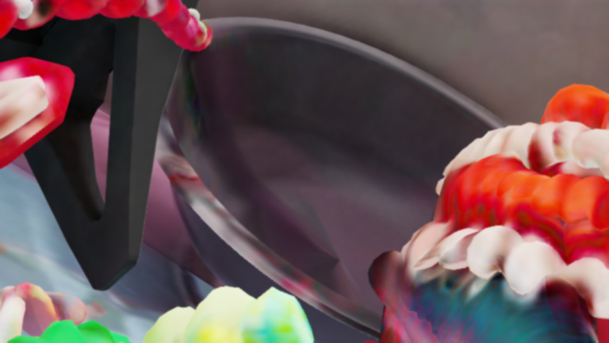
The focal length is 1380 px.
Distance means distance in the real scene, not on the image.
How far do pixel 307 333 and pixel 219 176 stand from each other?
239 mm

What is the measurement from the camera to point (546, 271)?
0.807 ft

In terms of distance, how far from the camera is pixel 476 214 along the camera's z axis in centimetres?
27.1

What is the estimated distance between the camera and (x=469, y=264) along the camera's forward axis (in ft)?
0.836

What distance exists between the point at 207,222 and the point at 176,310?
157 millimetres

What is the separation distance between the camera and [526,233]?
0.255 metres

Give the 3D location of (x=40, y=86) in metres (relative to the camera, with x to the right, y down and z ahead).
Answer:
(-0.039, -0.013, 0.205)

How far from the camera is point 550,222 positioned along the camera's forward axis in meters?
0.256

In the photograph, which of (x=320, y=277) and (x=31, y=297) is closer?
(x=31, y=297)

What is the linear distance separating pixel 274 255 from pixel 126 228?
4.3cm

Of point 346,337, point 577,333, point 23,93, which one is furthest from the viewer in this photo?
point 346,337

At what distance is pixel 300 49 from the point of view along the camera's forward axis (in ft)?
1.414

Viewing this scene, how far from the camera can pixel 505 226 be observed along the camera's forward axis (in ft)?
0.852

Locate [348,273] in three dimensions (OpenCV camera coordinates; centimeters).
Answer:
(1.3, 2.9, 39.7)

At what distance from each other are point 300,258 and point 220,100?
0.183 feet

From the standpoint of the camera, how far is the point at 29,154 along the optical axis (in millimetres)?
337

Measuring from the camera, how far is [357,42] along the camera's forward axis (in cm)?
44.4

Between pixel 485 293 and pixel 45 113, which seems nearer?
pixel 45 113

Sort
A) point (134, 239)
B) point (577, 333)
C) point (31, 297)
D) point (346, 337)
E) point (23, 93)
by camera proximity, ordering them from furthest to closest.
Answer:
point (346, 337), point (134, 239), point (31, 297), point (577, 333), point (23, 93)

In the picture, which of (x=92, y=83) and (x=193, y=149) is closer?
(x=92, y=83)

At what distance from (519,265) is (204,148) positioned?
6.88 inches

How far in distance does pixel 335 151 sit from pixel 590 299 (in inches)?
7.99

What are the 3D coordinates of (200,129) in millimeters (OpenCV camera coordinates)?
(-31, -12, 405)
